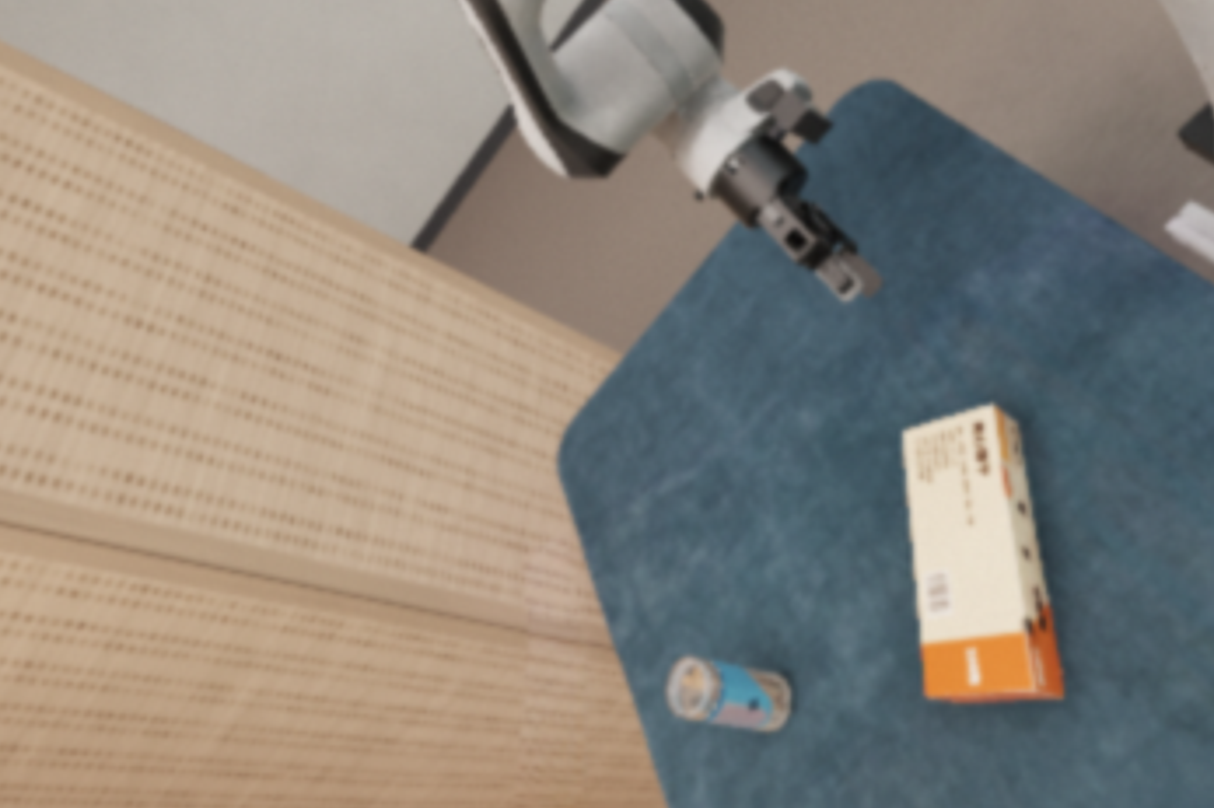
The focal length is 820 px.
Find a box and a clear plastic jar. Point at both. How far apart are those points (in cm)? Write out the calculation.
Box: pixel (974, 561), depth ≈ 65.3 cm
Clear plastic jar: pixel (760, 697), depth ≈ 75.1 cm
Difference in the image plane ≈ 22.0 cm
Depth difference = 75.1 - 65.3 = 9.8 cm
Total distance = √(difference in the image plane² + depth difference²) = √(22.0² + 9.8²) = 24.1 cm
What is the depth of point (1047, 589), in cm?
65.7
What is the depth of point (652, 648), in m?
0.938
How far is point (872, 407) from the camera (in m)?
0.848
